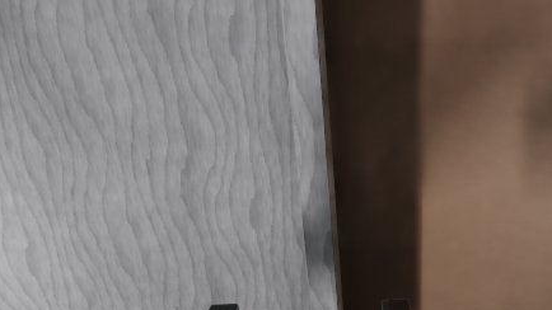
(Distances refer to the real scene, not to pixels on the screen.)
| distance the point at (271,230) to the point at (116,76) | 7.3 cm |
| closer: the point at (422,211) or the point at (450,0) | The point at (450,0) |
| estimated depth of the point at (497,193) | 21.4 cm |
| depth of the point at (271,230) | 22.3 cm |
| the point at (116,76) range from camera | 19.7 cm |
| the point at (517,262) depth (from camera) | 22.9 cm |
